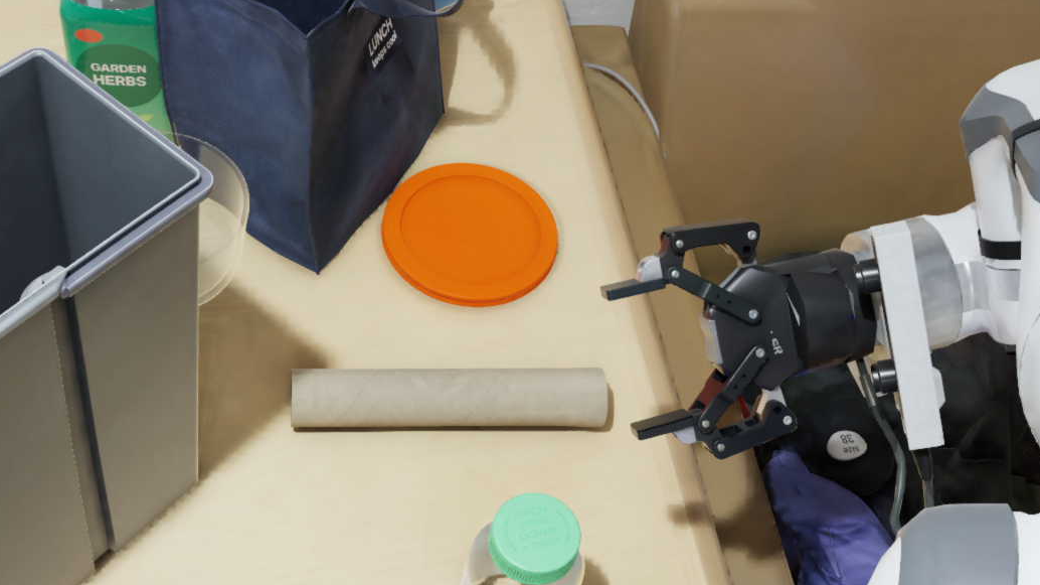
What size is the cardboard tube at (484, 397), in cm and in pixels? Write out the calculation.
Physical size ≈ 25.1 cm
Opposite edges: (290, 397), (607, 397)
Size in the image = 607 − 290 = 317 px
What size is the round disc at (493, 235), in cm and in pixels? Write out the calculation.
Physical size ≈ 15.7 cm
Opposite edges: (381, 235), (557, 235)
Size in the image = 557 − 381 = 176 px
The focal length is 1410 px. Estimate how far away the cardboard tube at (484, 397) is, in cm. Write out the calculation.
Distance = focal length × physical size / size in the image = 1410 × 25.1 / 317 = 111.6 cm
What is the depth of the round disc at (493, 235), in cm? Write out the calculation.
Distance = focal length × physical size / size in the image = 1410 × 15.7 / 176 = 125.8 cm
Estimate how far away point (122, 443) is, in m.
0.929
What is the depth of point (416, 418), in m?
1.112
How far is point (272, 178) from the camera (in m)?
1.164
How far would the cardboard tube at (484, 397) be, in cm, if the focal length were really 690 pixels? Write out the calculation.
Distance = focal length × physical size / size in the image = 690 × 25.1 / 317 = 54.6 cm
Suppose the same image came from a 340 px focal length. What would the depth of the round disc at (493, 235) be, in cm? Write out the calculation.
Distance = focal length × physical size / size in the image = 340 × 15.7 / 176 = 30.3 cm
